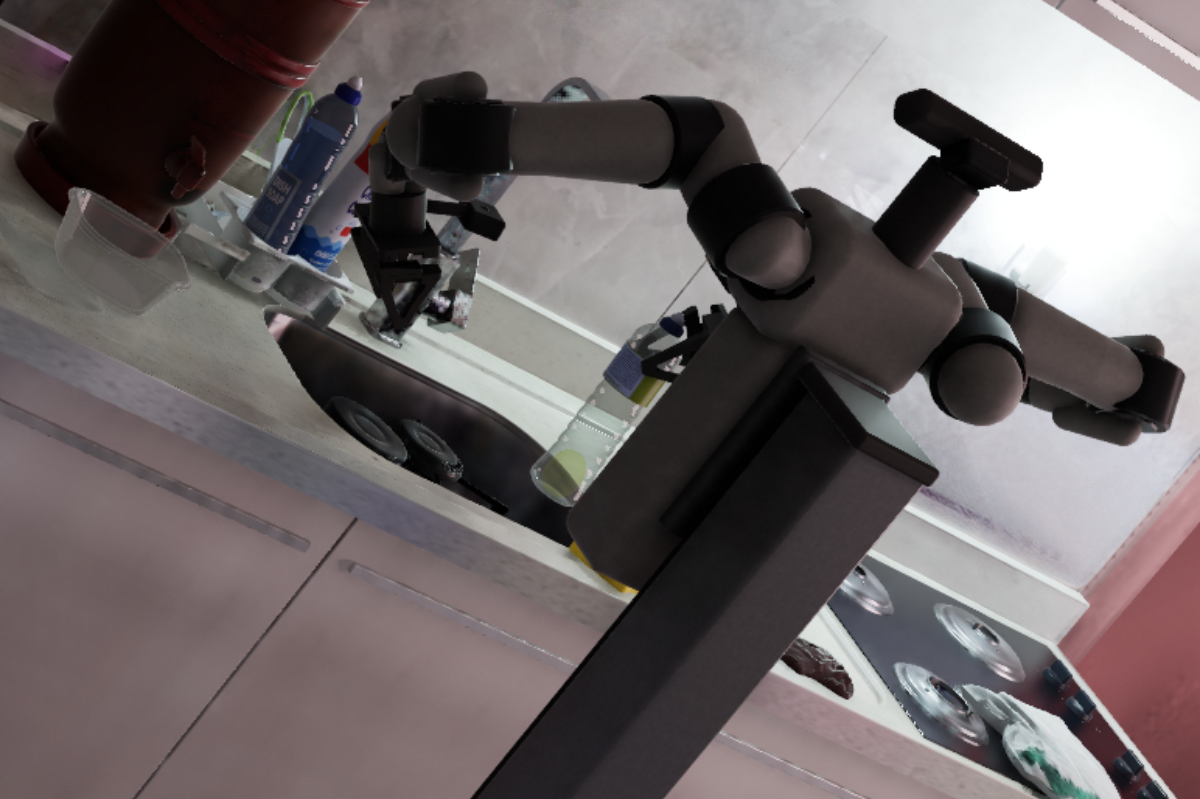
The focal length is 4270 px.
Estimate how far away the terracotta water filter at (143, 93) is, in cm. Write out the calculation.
Physical size ≈ 20.0 cm
Edges: (79, 43), (234, 163)
Size in the image = √((234 - 79)² + (163 - 43)²) = 196 px
Distance = focal length · physical size / size in the image = 4270 · 20.0 / 196 = 435.7 cm
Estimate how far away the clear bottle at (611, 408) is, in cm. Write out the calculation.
Physical size ≈ 21.6 cm
Edges: (547, 495), (668, 332)
Size in the image = √((668 - 547)² + (495 - 332)²) = 203 px
Distance = focal length · physical size / size in the image = 4270 · 21.6 / 203 = 454.3 cm
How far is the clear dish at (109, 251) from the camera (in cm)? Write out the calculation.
Physical size ≈ 13.3 cm
Edges: (62, 223), (177, 293)
Size in the image = √((177 - 62)² + (293 - 223)²) = 135 px
Distance = focal length · physical size / size in the image = 4270 · 13.3 / 135 = 420.7 cm
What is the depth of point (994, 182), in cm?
399.3
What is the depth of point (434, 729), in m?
4.486
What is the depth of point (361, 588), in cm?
434.6
